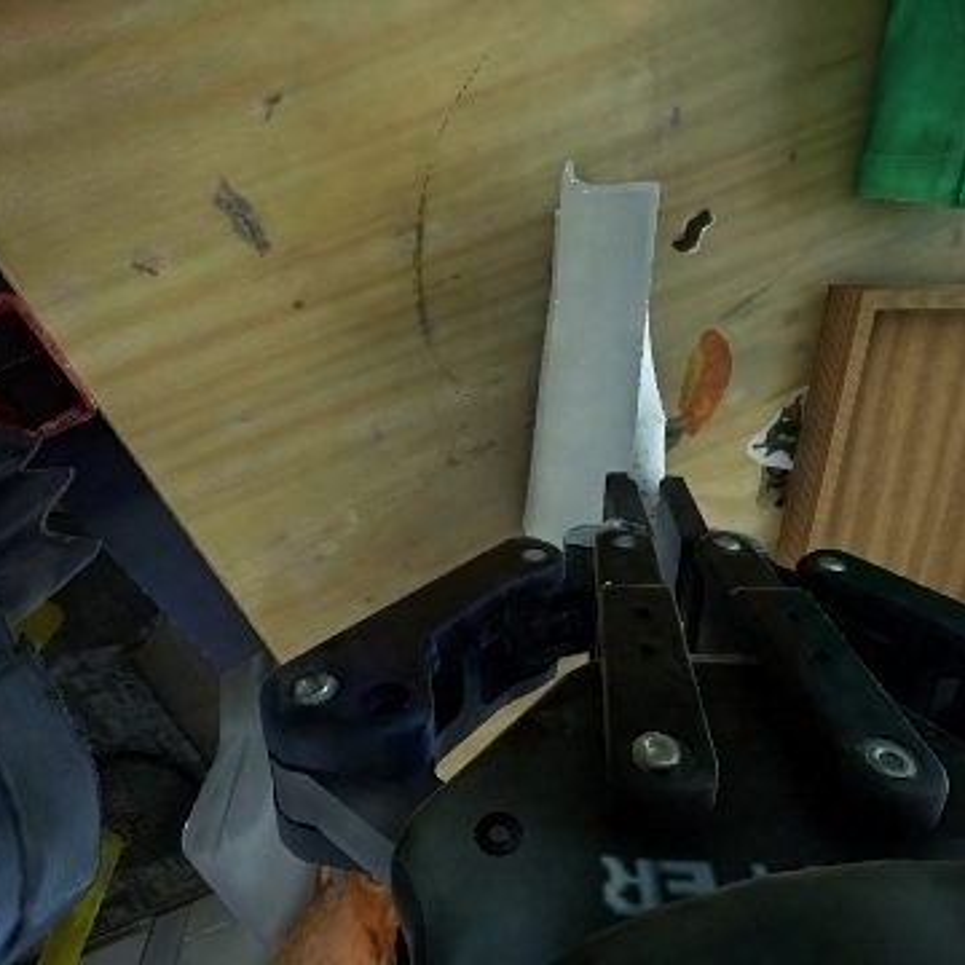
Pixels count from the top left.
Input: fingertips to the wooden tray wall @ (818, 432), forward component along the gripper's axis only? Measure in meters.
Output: 0.147 m.
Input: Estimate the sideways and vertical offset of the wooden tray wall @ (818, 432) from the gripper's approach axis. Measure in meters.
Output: 0.107 m right / 0.026 m down.
